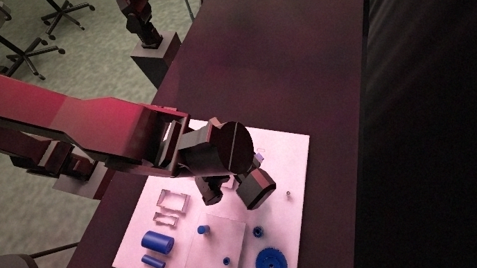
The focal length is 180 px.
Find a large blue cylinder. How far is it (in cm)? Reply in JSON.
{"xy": [155, 243], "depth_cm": 36.9}
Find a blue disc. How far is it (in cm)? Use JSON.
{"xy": [274, 256], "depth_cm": 35.2}
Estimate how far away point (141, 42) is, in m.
0.694
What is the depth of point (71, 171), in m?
0.446
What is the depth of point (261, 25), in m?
0.640
